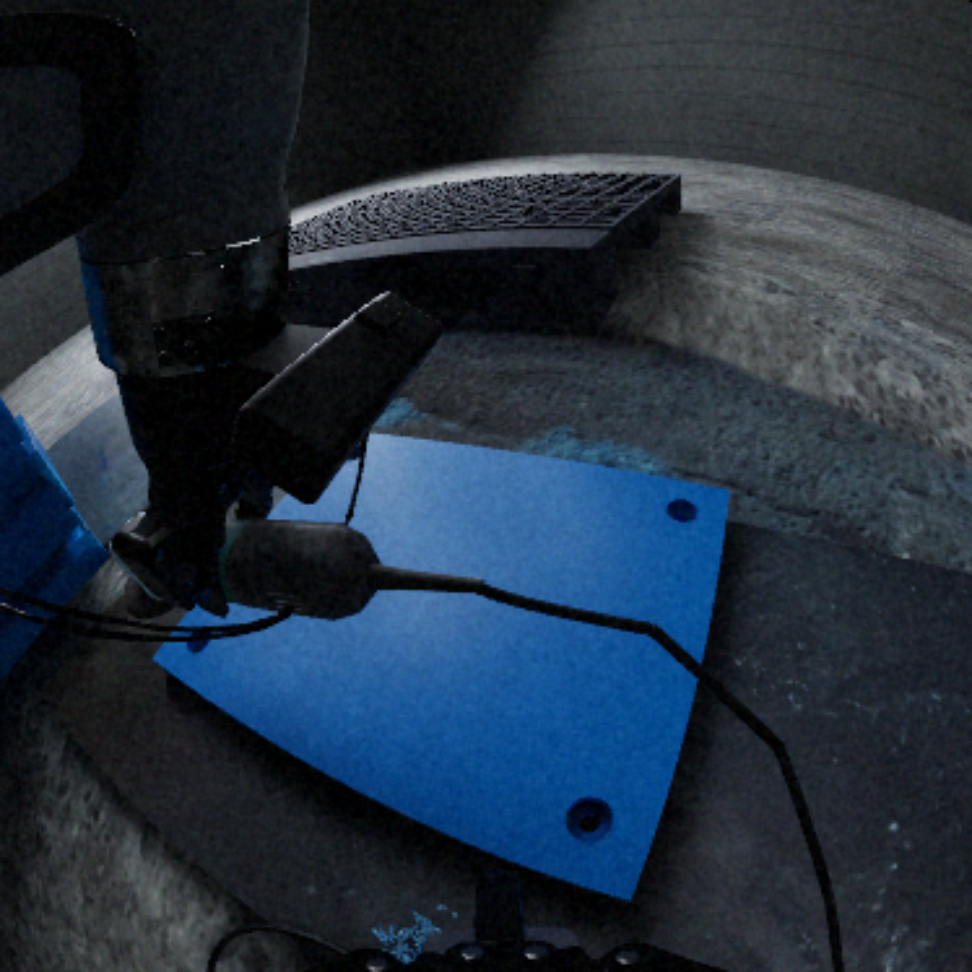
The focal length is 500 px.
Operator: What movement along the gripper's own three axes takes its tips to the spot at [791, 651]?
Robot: Right by 243 mm, then up by 47 mm, then forward by 221 mm.
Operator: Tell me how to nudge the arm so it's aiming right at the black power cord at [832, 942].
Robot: Right by 178 mm, then down by 100 mm.
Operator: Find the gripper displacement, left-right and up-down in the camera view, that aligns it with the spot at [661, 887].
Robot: Right by 109 mm, then down by 96 mm.
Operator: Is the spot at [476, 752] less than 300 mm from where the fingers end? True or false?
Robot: True.
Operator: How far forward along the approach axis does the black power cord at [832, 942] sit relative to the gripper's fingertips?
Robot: About 52 mm.
